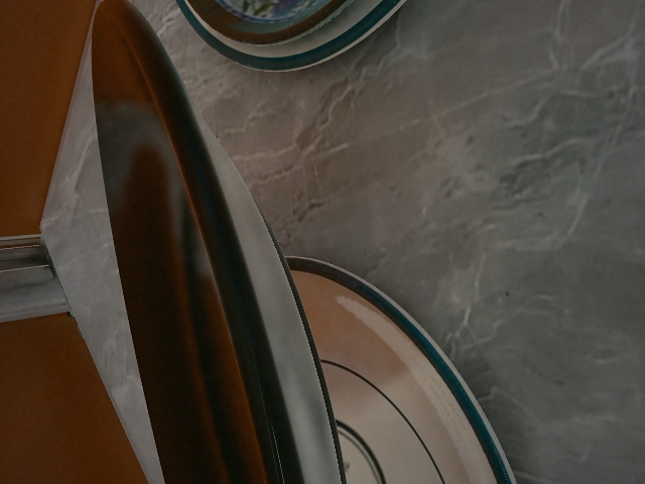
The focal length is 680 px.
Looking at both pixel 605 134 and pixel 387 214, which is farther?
pixel 387 214

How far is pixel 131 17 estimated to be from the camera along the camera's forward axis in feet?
0.298

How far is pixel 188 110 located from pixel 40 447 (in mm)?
407

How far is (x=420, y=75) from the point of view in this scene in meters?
0.201

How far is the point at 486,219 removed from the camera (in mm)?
189

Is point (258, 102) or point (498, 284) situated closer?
point (498, 284)

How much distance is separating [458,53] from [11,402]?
374mm

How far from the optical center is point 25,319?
19.14 inches

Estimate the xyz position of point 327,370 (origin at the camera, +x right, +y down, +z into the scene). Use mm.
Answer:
(2, 45, 238)

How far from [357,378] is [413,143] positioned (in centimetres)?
7.9

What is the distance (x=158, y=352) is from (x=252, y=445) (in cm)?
6.8

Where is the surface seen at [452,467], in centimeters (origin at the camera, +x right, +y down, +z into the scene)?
(3.7, 6.5, 19.7)

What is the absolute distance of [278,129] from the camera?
253mm

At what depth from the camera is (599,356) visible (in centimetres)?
16.8

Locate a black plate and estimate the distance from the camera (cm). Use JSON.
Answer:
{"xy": [186, 216], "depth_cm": 14.8}

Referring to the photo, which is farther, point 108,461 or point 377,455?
point 108,461

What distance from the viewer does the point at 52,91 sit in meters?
0.421

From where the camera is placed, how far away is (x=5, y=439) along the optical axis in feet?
1.367
